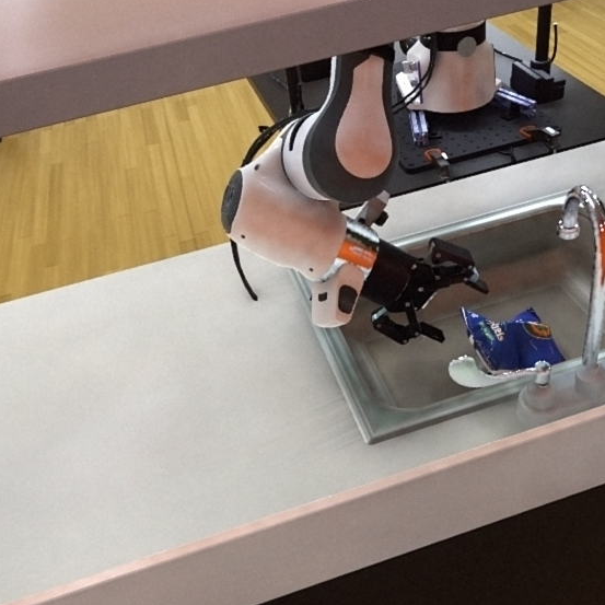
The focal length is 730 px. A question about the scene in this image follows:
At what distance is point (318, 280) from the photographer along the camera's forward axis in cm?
85.5

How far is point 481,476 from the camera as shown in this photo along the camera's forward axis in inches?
25.20

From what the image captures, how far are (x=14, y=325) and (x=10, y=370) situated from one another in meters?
0.10

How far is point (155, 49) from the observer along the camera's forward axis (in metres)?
0.36

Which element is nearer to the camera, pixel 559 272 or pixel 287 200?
pixel 287 200

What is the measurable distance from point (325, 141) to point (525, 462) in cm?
36.2

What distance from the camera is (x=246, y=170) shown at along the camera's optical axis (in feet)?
2.65

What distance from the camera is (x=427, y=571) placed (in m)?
0.71

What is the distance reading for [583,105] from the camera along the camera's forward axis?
4.557 ft

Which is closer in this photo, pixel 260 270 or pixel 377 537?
pixel 377 537

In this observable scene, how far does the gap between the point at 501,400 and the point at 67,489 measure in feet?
1.61

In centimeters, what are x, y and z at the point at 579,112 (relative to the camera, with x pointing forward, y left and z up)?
(137.1, -52.2, 35.9)

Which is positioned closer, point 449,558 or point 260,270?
point 449,558

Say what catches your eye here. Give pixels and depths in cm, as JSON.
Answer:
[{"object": "faucet spout", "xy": [597, 311], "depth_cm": 69.6}]

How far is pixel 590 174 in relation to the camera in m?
1.15

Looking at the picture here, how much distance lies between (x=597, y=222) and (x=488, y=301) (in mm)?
464

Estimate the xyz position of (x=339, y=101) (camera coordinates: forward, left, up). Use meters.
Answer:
(0.735, -0.038, 0.199)

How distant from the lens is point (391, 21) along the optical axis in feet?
1.26
